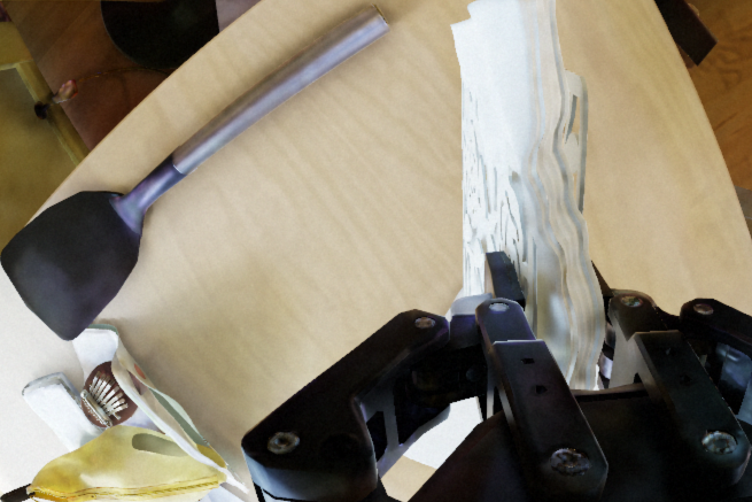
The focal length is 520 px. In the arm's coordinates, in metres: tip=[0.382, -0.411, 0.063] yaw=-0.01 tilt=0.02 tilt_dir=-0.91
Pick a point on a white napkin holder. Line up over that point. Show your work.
White napkin holder: pixel (477, 194)
Where the gripper would land: (494, 184)
Gap right in the picture ≈ -0.014 m
Gap up in the picture ≈ 0.013 m
Picture right, in the arm's axes = (cos(yaw), sin(yaw)) = (cos(-0.01), sin(-0.01)) = (1.000, -0.010)
Picture up, in the arm's axes = (-sin(yaw), cos(yaw)) = (0.010, 1.000)
Move = gap right × picture right + gap up × picture up = -0.014 × (1.000, -0.010) + 0.013 × (0.010, 1.000) = (-0.014, 0.013) m
New position = tip + move = (0.382, -0.411) + (-0.014, 0.013) = (0.368, -0.398) m
Length of the move = √((-0.014)² + 0.013²) = 0.019 m
Already lined up (within 0.02 m)? 0.019 < 0.02, so yes
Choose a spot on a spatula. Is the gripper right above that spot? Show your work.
Spatula: pixel (69, 295)
Where the gripper would land: (494, 184)
Gap right in the picture ≈ -0.313 m
Gap up in the picture ≈ -0.079 m
Picture right, in the arm's axes = (cos(yaw), sin(yaw)) = (cos(-0.01), sin(-0.01)) = (1.000, -0.010)
Picture up, in the arm's axes = (-sin(yaw), cos(yaw)) = (0.010, 1.000)
Move = gap right × picture right + gap up × picture up = -0.313 × (1.000, -0.010) + (-0.079) × (0.010, 1.000) = (-0.314, -0.076) m
New position = tip + move = (0.382, -0.411) + (-0.314, -0.076) = (0.068, -0.487) m
Length of the move = √((-0.314)² + (-0.076)²) = 0.323 m
Lined up (within 0.02 m)? 0.323 ≥ 0.02, so no
